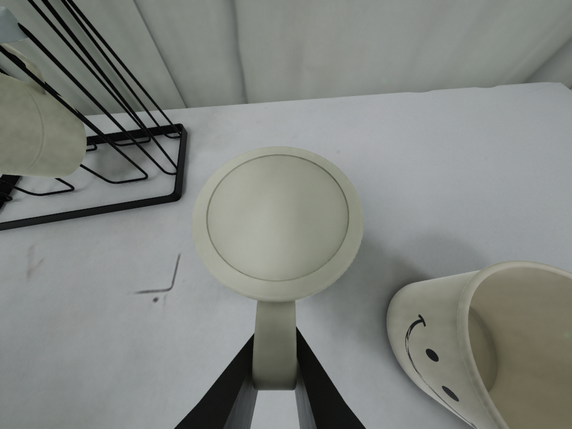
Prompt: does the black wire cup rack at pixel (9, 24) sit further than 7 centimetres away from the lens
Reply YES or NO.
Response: YES.

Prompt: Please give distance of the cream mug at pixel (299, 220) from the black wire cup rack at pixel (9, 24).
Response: 20.2 centimetres.

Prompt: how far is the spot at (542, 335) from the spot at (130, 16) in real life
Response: 48.7 centimetres.

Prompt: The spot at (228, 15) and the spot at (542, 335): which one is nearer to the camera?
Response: The spot at (542, 335).

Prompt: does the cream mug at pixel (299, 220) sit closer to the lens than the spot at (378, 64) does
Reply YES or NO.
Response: YES.

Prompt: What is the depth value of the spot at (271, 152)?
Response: 9.8 centimetres.

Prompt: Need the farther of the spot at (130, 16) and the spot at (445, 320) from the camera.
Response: The spot at (130, 16).

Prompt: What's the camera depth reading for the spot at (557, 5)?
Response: 21.9 centimetres.

